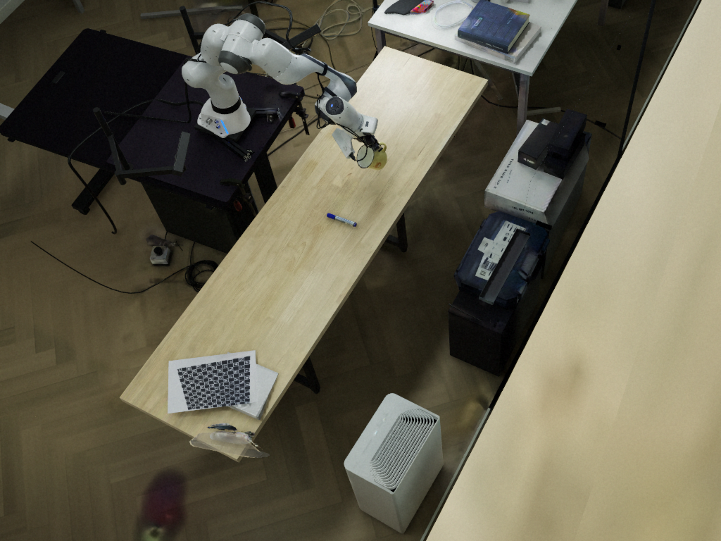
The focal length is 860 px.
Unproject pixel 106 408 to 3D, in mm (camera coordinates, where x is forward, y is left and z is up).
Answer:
(3825, 1124, -613)

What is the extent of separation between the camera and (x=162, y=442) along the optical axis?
3710mm

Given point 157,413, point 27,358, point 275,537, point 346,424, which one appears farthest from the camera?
point 27,358

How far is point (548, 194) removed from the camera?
3.509 metres

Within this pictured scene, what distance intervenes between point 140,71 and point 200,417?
5.635 feet

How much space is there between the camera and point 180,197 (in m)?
3.916

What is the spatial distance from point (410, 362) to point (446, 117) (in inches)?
41.88

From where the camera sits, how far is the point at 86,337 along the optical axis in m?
4.035

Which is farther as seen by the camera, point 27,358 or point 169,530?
point 27,358

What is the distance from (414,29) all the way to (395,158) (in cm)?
71.0

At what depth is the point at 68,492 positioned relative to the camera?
11.929 feet

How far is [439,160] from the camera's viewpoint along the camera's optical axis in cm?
436.4

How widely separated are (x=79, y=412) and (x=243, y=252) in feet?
3.800

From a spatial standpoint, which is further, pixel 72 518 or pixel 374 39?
pixel 374 39

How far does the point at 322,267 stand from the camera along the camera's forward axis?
3276 millimetres

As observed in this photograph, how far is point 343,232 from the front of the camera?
3354mm

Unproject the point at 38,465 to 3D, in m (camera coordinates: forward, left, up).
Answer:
(3.716, 1.386, -0.841)
